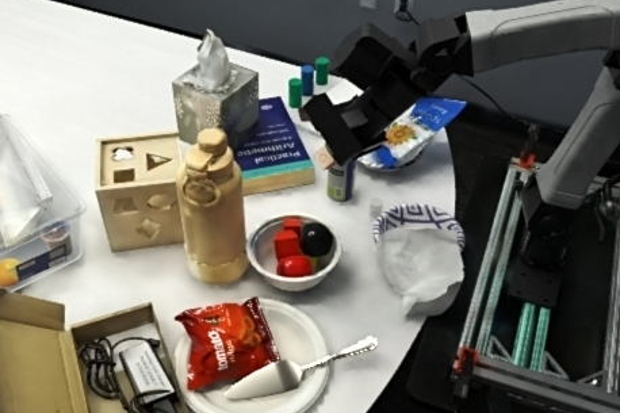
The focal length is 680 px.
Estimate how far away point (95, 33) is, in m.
1.685
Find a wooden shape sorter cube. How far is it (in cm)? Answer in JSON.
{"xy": [149, 209], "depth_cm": 109.6}
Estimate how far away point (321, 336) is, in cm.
100.5
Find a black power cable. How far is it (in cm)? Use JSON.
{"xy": [161, 409], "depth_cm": 90.8}
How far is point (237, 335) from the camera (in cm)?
96.8
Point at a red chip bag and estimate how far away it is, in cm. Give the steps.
Location: (224, 333)
Edges: (191, 349), (270, 331)
Apparent span = sqrt((270 - 191)^2 + (349 - 331)^2) = 81 px
Physical span: about 12.0 cm
Depth = focal length * physical span / apparent span = 680 * 12.0 / 81 = 100.7 cm
